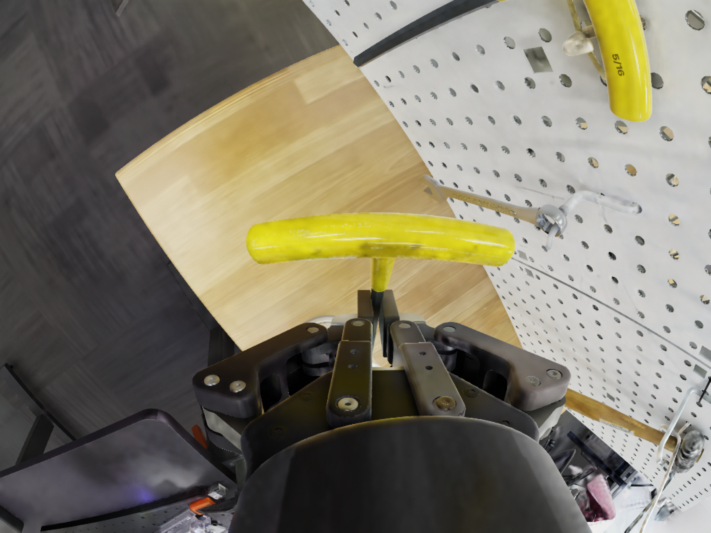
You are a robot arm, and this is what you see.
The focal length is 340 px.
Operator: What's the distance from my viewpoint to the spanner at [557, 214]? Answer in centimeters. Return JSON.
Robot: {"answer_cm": 16.7}
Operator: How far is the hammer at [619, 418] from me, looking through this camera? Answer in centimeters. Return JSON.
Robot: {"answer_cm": 25.5}
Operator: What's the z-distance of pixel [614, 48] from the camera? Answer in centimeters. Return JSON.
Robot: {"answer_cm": 7.7}
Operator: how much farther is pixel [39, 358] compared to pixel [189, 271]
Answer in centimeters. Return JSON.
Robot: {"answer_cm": 58.8}
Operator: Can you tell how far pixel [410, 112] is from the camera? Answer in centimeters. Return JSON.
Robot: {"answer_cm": 29.3}
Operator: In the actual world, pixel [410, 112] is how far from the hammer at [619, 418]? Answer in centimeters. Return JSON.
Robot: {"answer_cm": 37.8}
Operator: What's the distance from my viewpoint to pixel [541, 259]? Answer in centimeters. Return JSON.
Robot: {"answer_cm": 28.3}
